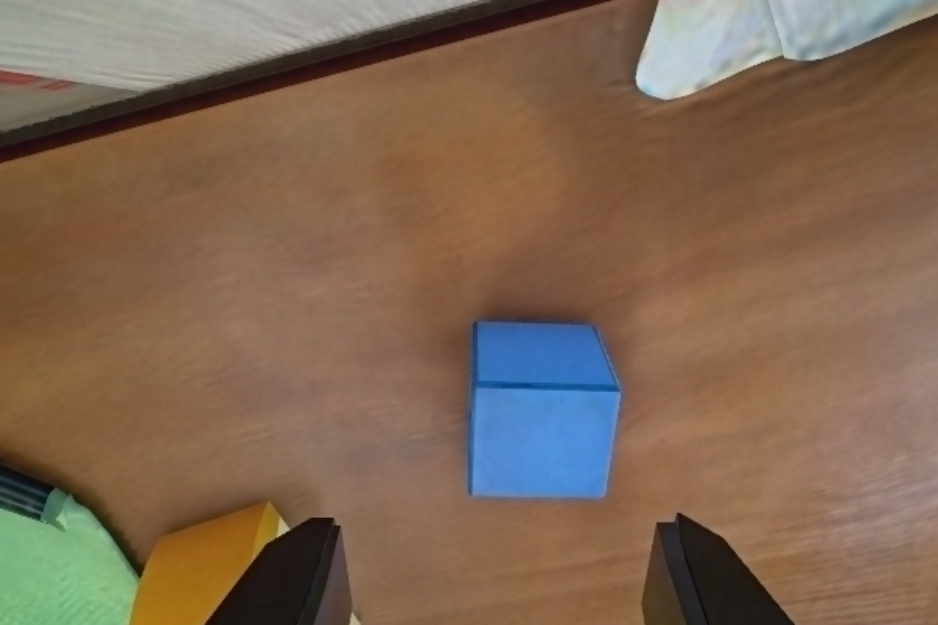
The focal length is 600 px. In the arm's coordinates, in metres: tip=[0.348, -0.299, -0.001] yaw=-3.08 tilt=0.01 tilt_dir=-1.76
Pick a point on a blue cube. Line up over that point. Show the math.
Blue cube: pixel (521, 451)
Where the gripper would land: (493, 469)
Error right in the picture ≈ 0.006 m
Error up in the picture ≈ 0.005 m
Picture right, in the arm's axes = (cos(yaw), sin(yaw)) = (cos(-3.08), sin(-3.08)) = (-0.998, -0.062)
Picture up, in the arm's axes = (-sin(yaw), cos(yaw)) = (0.062, -0.998)
Move = error right × picture right + error up × picture up = 0.006 × (-0.998, -0.062) + 0.005 × (0.062, -0.998) = (-0.006, -0.005) m
Goal = tip + move = (0.348, -0.299) + (-0.006, -0.005) = (0.342, -0.304) m
Length of the move = √((-0.006)² + (-0.005)²) = 0.008 m
Lined up before the move (within 0.02 m)? 0.008 < 0.02, so yes
